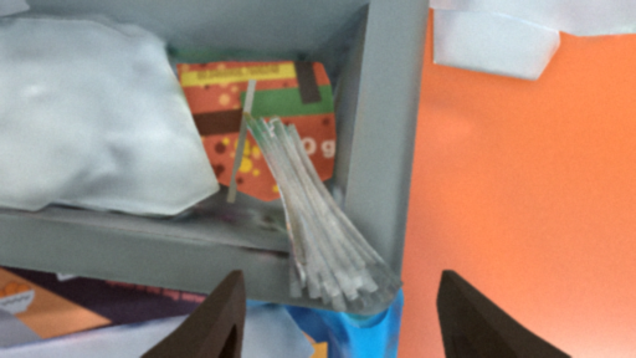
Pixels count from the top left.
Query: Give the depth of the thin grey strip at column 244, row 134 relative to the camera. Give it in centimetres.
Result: 20.6 cm.
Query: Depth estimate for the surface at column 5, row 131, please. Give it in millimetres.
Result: 180 mm.
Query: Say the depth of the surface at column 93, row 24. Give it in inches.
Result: 8.0 in.
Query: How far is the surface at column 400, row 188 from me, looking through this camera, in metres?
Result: 0.156 m.
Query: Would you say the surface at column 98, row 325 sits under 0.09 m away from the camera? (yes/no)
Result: No.
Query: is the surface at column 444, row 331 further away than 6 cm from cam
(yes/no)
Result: Yes.
